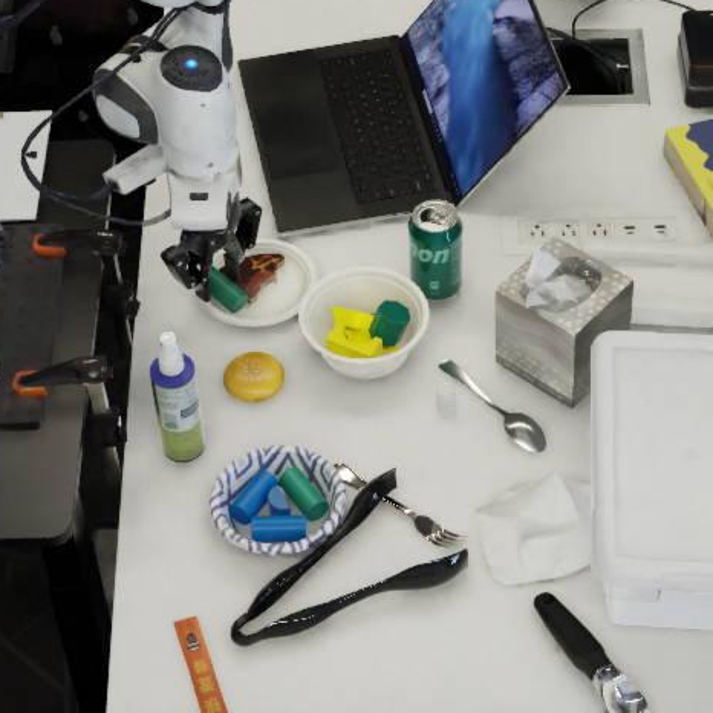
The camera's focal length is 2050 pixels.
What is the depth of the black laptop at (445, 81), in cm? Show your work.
True size ≈ 40.7 cm
Opposite edges: (264, 177), (545, 29)
Apparent size = √((545 − 264)² + (177 − 29)²) = 318 px
Depth = focal length × true size / apparent size = 2050 × 40.7 / 318 = 262.4 cm
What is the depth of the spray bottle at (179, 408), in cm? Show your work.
True size ≈ 5.0 cm
Opposite edges: (156, 412), (200, 405)
Apparent size = √((200 − 156)² + (412 − 405)²) = 45 px
Depth = focal length × true size / apparent size = 2050 × 5.0 / 45 = 227.8 cm
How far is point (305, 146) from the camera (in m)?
2.69
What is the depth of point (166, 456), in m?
2.36
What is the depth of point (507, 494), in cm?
225.6
